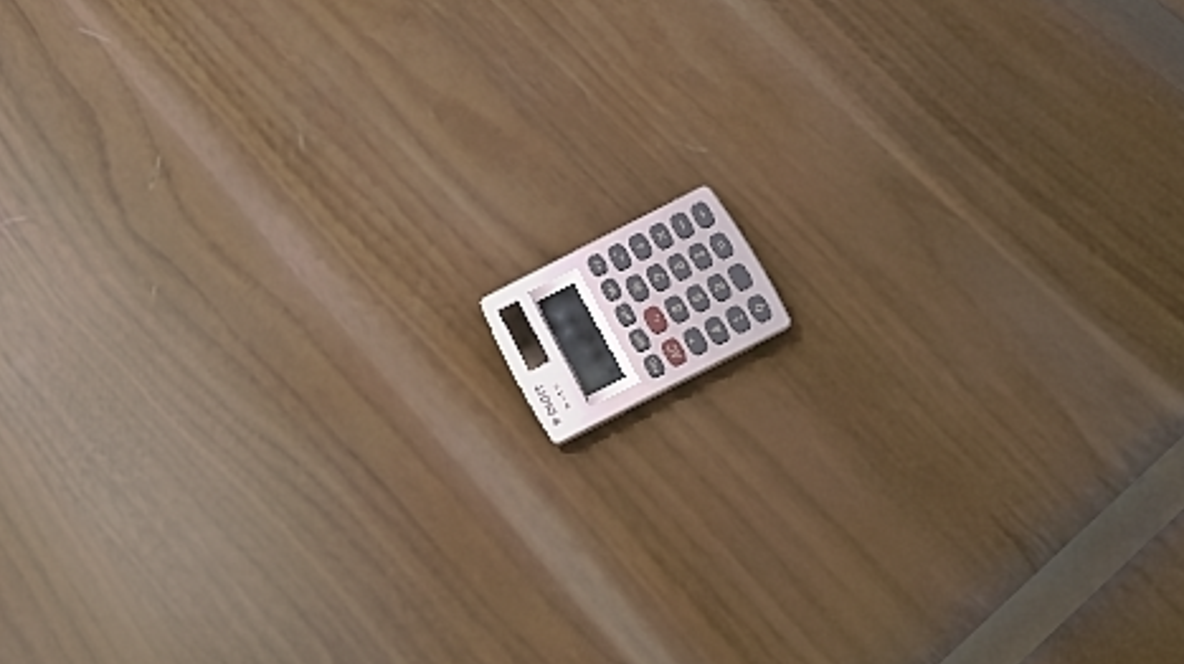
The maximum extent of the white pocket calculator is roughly 86 millimeters.
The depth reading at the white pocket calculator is 590 millimeters.
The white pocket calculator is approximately 54 millimeters in width.
